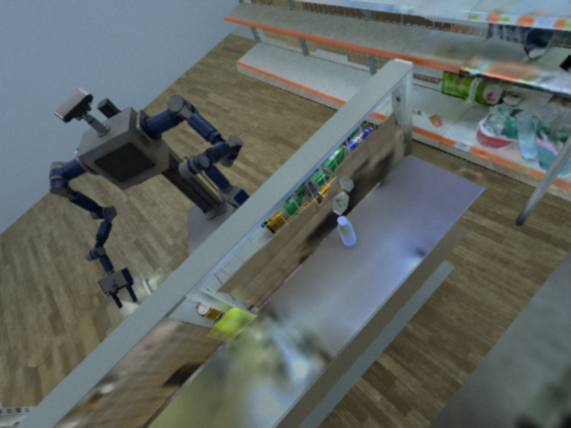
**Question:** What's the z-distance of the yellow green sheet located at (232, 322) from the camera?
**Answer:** 932 millimeters

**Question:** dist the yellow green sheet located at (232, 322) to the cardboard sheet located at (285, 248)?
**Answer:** 297 millimeters

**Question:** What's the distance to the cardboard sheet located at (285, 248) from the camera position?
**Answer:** 988 millimeters

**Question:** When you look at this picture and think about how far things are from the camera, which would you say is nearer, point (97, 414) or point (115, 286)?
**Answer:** Point (97, 414)

